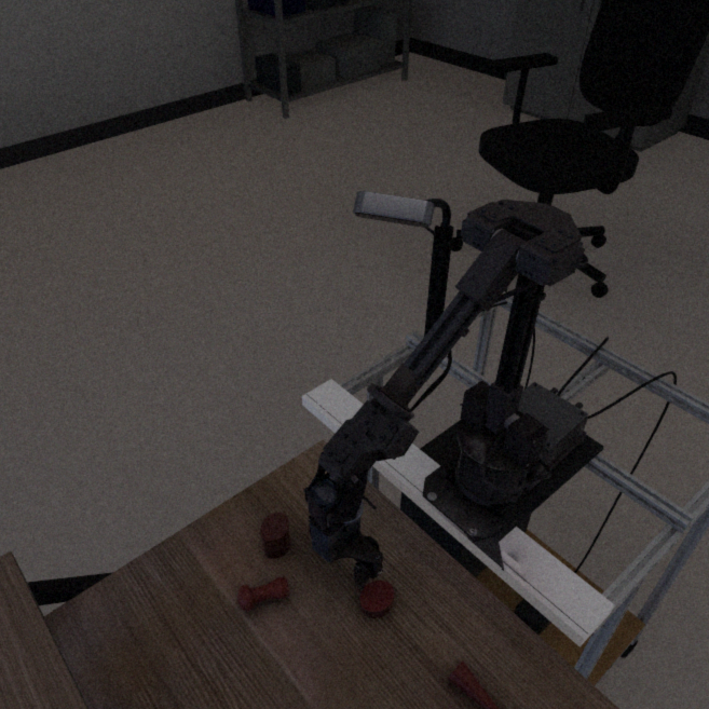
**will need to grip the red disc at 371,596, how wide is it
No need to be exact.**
~4 cm

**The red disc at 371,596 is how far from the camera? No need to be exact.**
~70 cm

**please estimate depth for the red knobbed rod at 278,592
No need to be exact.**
~71 cm

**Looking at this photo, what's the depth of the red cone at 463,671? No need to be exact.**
~63 cm

